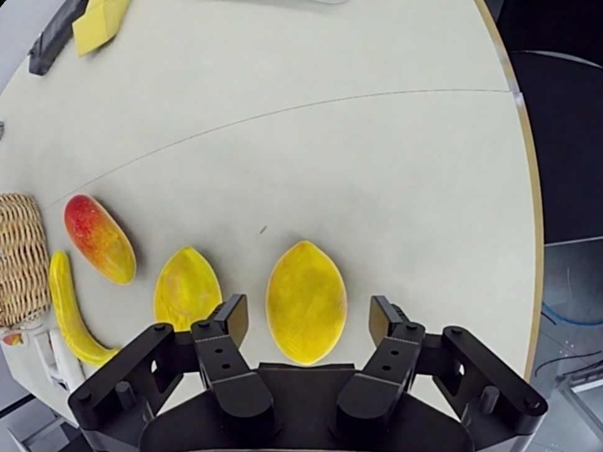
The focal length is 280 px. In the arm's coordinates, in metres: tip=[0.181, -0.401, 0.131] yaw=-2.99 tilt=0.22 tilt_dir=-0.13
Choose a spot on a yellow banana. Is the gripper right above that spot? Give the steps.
Yellow banana: at (86, 346)
Spot straight below the gripper: (321, 290)
Error right in the picture ≈ -0.272 m
Error up in the picture ≈ -0.091 m
Picture right, in the arm's axes = (cos(yaw), sin(yaw)) = (cos(-2.99), sin(-2.99)) = (-0.989, -0.151)
Picture up, in the arm's axes = (-sin(yaw), cos(yaw)) = (0.151, -0.989)
Move = error right × picture right + error up × picture up = -0.272 × (-0.989, -0.151) + (-0.091) × (0.151, -0.989) = (0.255, 0.131) m
Target = tip + move = (0.181, -0.401) + (0.255, 0.131) = (0.436, -0.270) m
Distance to move = √(0.255² + 0.131²) = 0.287 m
Lined up (within 0.02 m)? 0.287 ≥ 0.02, so no
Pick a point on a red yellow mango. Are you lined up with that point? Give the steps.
Red yellow mango: at (115, 263)
Spot straight below the gripper: (321, 290)
Error right in the picture ≈ -0.164 m
Error up in the picture ≈ 0.016 m
Picture right, in the arm's axes = (cos(yaw), sin(yaw)) = (cos(-2.99), sin(-2.99)) = (-0.989, -0.151)
Picture up, in the arm's axes = (-sin(yaw), cos(yaw)) = (0.151, -0.989)
Move = error right × picture right + error up × picture up = -0.164 × (-0.989, -0.151) + 0.016 × (0.151, -0.989) = (0.165, 0.009) m
Target = tip + move = (0.181, -0.401) + (0.165, 0.009) = (0.346, -0.392) m
Distance to move = √(0.165² + 0.009²) = 0.165 m
Lined up (within 0.02 m)? 0.165 ≥ 0.02, so no
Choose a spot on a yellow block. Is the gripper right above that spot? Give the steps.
Yellow block: at (98, 34)
Spot straight below the gripper: (321, 290)
Error right in the picture ≈ -0.267 m
Error up in the picture ≈ 0.280 m
Picture right, in the arm's axes = (cos(yaw), sin(yaw)) = (cos(-2.99), sin(-2.99)) = (-0.989, -0.151)
Picture up, in the arm's axes = (-sin(yaw), cos(yaw)) = (0.151, -0.989)
Move = error right × picture right + error up × picture up = -0.267 × (-0.989, -0.151) + 0.280 × (0.151, -0.989) = (0.306, -0.237) m
Target = tip + move = (0.181, -0.401) + (0.306, -0.237) = (0.487, -0.638) m
Distance to move = √(0.306² + (-0.237)²) = 0.387 m
Lined up (within 0.02 m)? 0.387 ≥ 0.02, so no
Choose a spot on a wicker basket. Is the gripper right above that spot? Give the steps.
Wicker basket: at (13, 201)
Spot straight below the gripper: (321, 290)
Error right in the picture ≈ -0.429 m
Error up in the picture ≈ 0.090 m
Picture right, in the arm's axes = (cos(yaw), sin(yaw)) = (cos(-2.99), sin(-2.99)) = (-0.989, -0.151)
Picture up, in the arm's axes = (-sin(yaw), cos(yaw)) = (0.151, -0.989)
Move = error right × picture right + error up × picture up = -0.429 × (-0.989, -0.151) + 0.090 × (0.151, -0.989) = (0.438, -0.024) m
Target = tip + move = (0.181, -0.401) + (0.438, -0.024) = (0.619, -0.425) m
Distance to move = √(0.438² + (-0.024)²) = 0.439 m
Lined up (within 0.02 m)? 0.439 ≥ 0.02, so no
